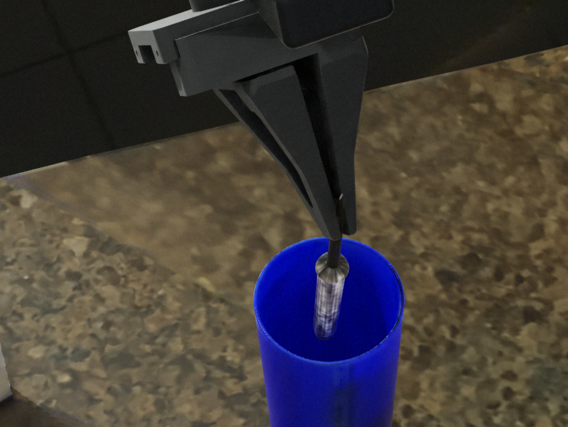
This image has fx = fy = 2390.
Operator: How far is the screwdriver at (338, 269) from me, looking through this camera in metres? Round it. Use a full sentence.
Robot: From where the picture was taken, the screwdriver at (338, 269) is about 1.0 m away.
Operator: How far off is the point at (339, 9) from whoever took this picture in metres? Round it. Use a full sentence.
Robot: The estimated depth of the point at (339, 9) from the camera is 0.8 m.
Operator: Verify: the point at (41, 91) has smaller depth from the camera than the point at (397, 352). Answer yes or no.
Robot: no
